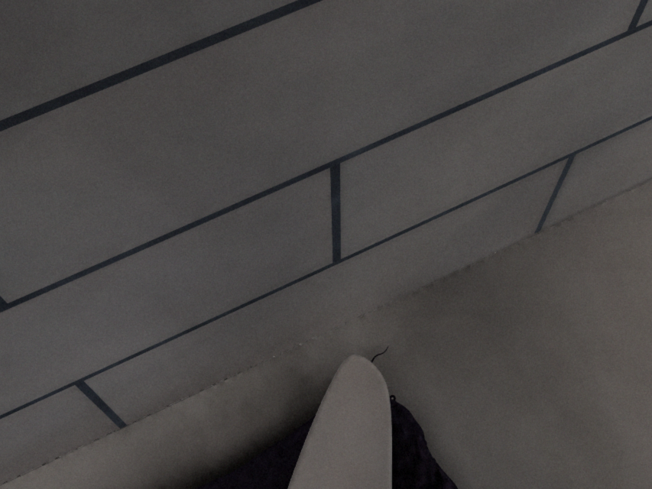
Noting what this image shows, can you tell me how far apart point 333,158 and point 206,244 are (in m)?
0.02

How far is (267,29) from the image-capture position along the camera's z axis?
0.10 m

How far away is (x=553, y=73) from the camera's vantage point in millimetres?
138

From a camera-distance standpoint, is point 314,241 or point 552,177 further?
point 552,177

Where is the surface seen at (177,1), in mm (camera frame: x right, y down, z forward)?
(-14, -23, 87)

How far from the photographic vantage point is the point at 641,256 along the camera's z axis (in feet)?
0.67

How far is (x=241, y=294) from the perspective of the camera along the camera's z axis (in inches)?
6.17

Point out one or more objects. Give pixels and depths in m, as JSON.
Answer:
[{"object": "knife", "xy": [344, 441], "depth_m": 0.147}]

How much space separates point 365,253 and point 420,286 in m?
0.04

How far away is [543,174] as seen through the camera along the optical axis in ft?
0.57

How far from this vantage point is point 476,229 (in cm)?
18.4

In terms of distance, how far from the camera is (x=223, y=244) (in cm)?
13.6

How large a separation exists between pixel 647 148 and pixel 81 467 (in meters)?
0.14

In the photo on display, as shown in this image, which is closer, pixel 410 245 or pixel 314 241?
pixel 314 241

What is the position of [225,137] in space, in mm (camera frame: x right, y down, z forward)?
(-12, -13, 111)

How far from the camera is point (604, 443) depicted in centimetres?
18.6

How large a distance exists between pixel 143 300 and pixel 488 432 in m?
0.08

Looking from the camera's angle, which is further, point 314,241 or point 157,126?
point 314,241
